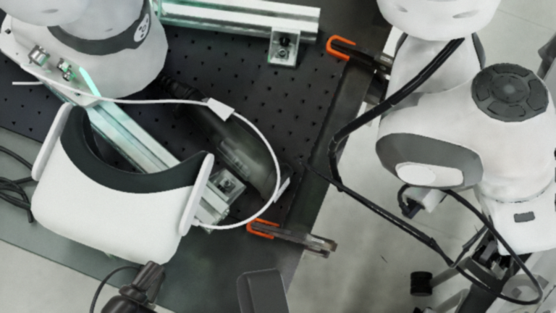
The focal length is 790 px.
measured depth of the headset at pixel x=167, y=209 (cm): 90.7
depth of the spot at pixel x=297, y=77 (cm): 111.4
depth to the spot at pixel x=45, y=45 (cm): 98.7
which farther the spot at pixel x=274, y=301 vs the spot at pixel x=119, y=48: spot at pixel x=119, y=48
